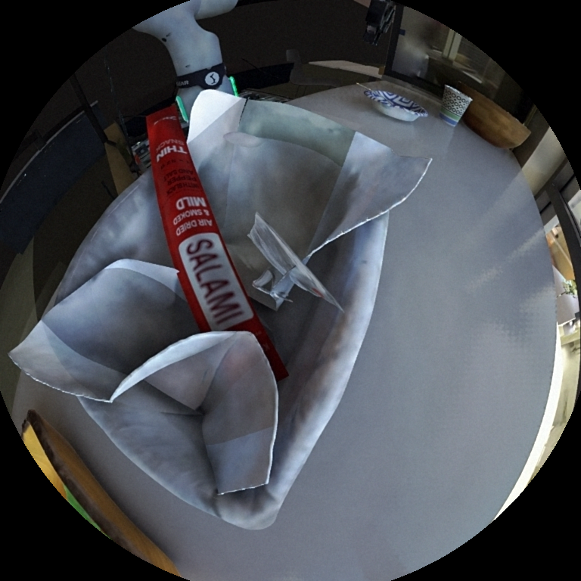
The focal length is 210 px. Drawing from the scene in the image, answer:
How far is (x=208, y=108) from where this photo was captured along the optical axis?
98mm

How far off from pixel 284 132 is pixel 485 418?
28.2cm

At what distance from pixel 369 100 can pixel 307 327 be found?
583 mm

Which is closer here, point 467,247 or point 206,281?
point 206,281

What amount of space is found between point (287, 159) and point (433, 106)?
84.8cm

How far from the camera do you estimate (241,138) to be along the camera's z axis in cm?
11.1

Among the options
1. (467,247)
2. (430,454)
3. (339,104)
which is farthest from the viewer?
(339,104)

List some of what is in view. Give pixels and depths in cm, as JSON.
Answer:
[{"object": "red sachet", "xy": [191, 208], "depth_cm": 9.1}, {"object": "patterned paper bowl", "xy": [396, 112], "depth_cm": 28.7}, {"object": "small silvery packet", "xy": [274, 256], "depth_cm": 7.6}, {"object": "paper cup", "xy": [452, 117], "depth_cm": 32.4}]

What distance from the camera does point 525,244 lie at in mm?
187

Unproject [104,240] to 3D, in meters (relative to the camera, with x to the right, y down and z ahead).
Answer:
(-0.109, -0.029, 0.087)

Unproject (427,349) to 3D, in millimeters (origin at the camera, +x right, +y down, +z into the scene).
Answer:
(111, 48, 141)

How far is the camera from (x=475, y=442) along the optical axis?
0.338 feet

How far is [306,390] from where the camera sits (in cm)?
6.0

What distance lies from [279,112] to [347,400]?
7.43 inches

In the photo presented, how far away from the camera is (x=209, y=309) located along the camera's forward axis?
0.281ft

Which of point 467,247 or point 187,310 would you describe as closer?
point 187,310

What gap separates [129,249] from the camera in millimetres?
108

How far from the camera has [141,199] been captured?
0.103 meters
